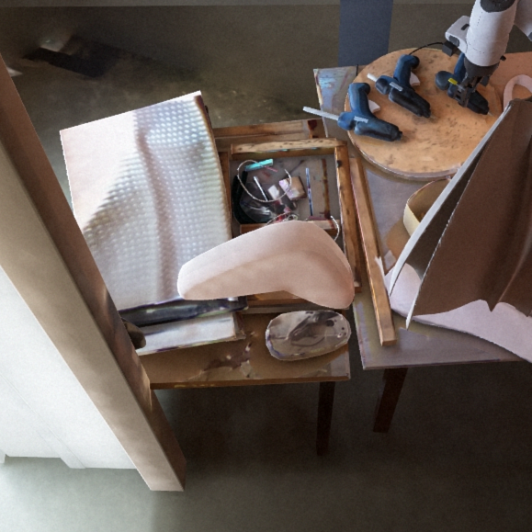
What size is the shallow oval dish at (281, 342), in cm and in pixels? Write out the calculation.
True span ≈ 18.3 cm
Opposite edges: (266, 340), (349, 327)
Span in the image = sqrt((349 - 266)^2 + (340 - 327)^2) = 84 px
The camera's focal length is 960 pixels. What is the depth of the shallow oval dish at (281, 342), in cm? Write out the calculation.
Depth = focal length * true span / span in the image = 960 * 18.3 / 84 = 209.1 cm
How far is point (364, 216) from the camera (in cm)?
215.9
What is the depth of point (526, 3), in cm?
197.3
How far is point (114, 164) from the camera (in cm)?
218.9
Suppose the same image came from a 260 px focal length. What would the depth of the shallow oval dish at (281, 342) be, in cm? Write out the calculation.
Depth = focal length * true span / span in the image = 260 * 18.3 / 84 = 56.6 cm
